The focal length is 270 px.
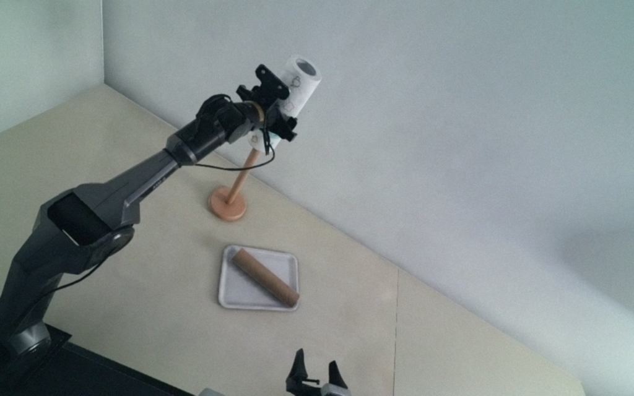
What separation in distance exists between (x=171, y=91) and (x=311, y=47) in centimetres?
53.3

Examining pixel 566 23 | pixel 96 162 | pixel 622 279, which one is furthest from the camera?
pixel 622 279

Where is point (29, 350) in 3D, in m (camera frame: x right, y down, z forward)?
(-0.460, 0.244, 0.439)

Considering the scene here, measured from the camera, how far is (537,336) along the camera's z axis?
1349 millimetres

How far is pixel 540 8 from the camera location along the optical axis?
1.865ft

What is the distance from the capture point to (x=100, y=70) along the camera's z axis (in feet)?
3.113

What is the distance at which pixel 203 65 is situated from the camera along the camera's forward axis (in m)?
0.849

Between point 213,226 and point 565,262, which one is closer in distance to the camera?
point 213,226

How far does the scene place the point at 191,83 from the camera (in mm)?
903

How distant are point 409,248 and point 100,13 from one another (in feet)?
4.375

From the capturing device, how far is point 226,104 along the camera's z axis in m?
0.460

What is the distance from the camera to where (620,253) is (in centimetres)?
90.9

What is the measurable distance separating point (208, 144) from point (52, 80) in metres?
0.747

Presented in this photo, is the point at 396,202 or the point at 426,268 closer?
the point at 396,202

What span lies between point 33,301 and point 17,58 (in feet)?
2.179

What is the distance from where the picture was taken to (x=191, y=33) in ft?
2.599

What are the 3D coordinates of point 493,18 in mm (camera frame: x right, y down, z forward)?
(384, -392, 598)
